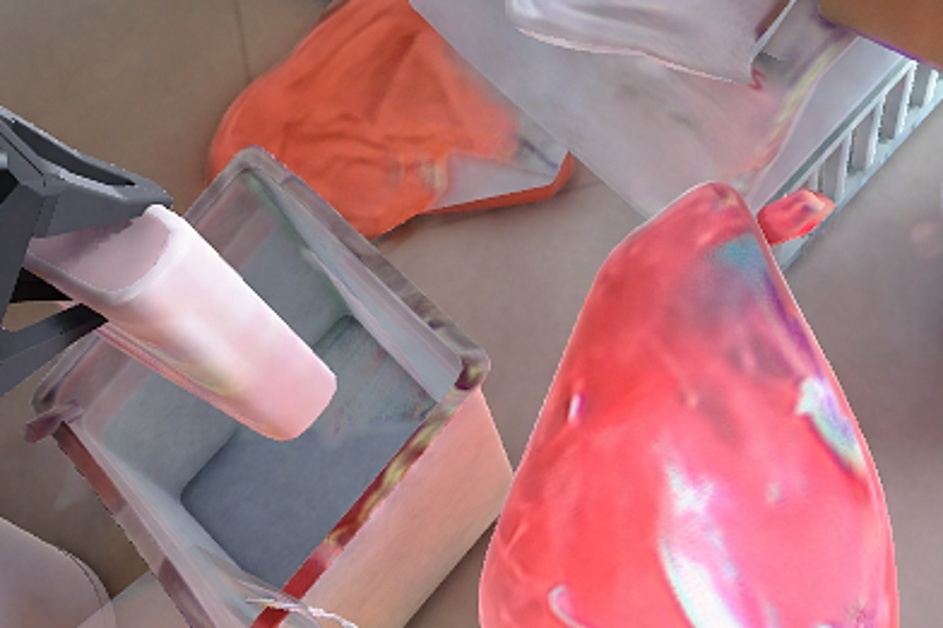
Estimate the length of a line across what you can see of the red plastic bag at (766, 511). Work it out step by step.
Real size ~ 17.7 cm
Edge pixels: (536, 420), (894, 563)
Apparent size = sqrt((894 - 536)**2 + (563 - 420)**2) = 386 px
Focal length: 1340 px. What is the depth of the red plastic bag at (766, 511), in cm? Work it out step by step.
Distance from the camera = focal length * real size / apparent size = 1340 * 17.7 / 386 = 61.4 cm
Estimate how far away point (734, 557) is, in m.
0.567
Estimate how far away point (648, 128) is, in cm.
74.5
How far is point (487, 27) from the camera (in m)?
0.823
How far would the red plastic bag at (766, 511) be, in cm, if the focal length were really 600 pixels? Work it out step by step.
Distance from the camera = focal length * real size / apparent size = 600 * 17.7 / 386 = 27.5 cm
